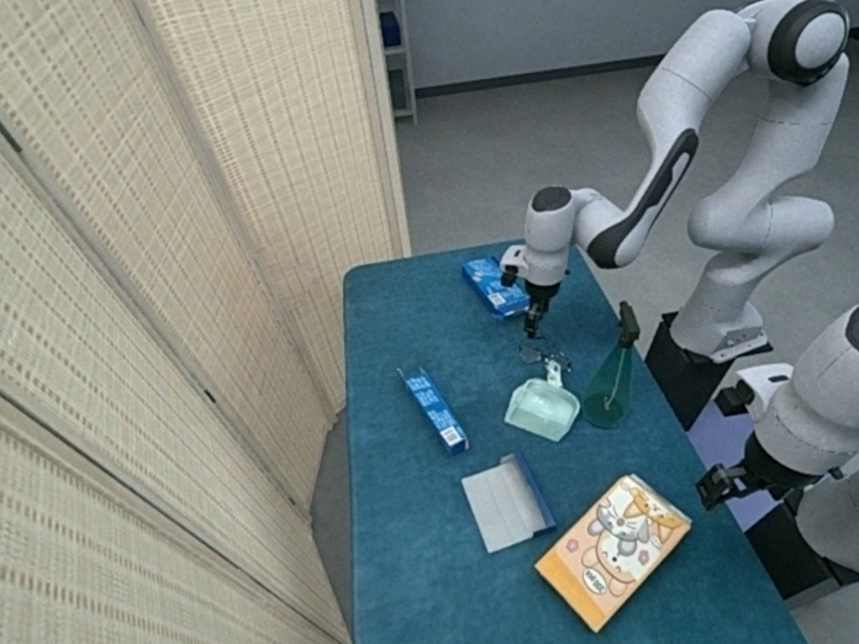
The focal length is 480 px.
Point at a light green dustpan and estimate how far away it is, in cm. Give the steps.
Pixel: (547, 402)
Opposite edges: (519, 387), (578, 410)
Size in the image = √((578 − 519)² + (410 − 387)²) = 63 px
Actual size ≈ 14.4 cm
Depth = focal length × actual size / size in the image = 480 × 14.4 / 63 = 109.7 cm
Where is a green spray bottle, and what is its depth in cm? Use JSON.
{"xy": [601, 405], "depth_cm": 98.8}
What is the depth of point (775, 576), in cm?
97.9
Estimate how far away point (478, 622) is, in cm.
82.9
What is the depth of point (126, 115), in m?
0.833
